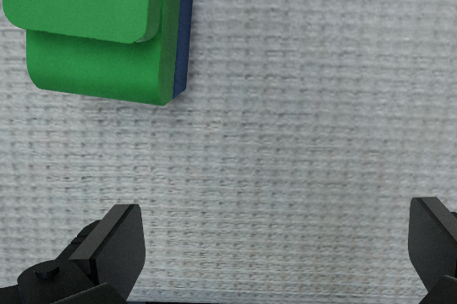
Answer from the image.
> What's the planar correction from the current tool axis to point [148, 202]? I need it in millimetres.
Aligning the claw with point [148, 202] in the gripper's own frame takes 87 mm left and 58 mm down.
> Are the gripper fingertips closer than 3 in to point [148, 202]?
no
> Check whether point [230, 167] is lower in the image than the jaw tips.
No.
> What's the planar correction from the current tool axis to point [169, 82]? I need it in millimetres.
It's 56 mm left and 32 mm up in the gripper's frame.
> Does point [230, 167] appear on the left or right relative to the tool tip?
Pretty sure it's left.
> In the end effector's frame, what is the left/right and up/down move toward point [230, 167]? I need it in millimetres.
To line the gripper up with point [230, 167] in its own frame, it should move 29 mm left and 32 mm down.
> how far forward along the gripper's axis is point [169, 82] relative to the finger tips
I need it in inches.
I'd say 4.1 in.
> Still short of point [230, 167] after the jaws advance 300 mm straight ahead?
no
